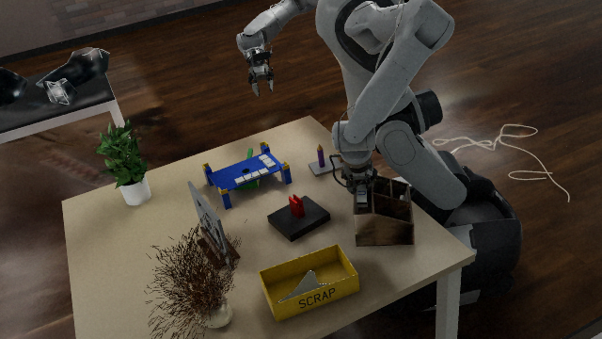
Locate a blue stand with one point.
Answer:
(212, 178)

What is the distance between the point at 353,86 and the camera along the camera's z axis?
173.9cm

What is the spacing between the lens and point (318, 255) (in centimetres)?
136.6

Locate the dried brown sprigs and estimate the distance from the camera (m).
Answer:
(213,308), 1.208 m

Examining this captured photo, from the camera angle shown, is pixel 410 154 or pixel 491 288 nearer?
pixel 410 154

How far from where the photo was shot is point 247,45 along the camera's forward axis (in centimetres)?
198.5

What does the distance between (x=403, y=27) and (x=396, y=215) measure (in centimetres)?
56.2

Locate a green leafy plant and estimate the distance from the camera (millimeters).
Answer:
[134,171], 1709 millimeters

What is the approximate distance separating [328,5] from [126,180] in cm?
87.3

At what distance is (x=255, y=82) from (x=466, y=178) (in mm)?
906

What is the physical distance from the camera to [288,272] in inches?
53.48

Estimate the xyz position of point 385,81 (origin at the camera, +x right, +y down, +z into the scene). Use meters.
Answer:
(0.196, -0.205, 1.167)

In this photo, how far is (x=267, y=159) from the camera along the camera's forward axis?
1785 millimetres

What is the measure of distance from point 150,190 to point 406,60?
1070 mm

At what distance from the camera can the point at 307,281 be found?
1309 mm

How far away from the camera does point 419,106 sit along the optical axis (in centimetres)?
182.6

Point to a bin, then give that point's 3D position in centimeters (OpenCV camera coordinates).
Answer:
[274,280], at (-7.2, 29.8, 135.4)

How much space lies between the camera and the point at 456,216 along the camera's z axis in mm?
2283

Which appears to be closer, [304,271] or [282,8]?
[304,271]

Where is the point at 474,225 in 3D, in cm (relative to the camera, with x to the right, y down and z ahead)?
(69.6, 22.4, 201.1)

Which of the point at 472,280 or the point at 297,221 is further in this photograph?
the point at 472,280

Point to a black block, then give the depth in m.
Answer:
[305,211], 1.563 m
